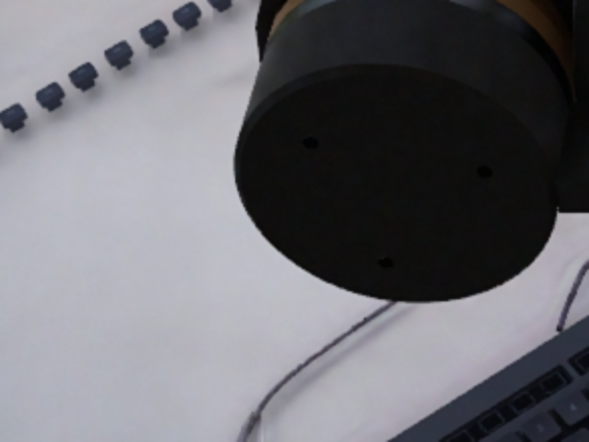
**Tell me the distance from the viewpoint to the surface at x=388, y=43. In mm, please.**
660 millimetres.

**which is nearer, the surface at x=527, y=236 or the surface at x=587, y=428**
The surface at x=527, y=236.

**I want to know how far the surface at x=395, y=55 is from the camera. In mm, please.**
657 millimetres.

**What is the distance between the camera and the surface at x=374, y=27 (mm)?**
665 millimetres.

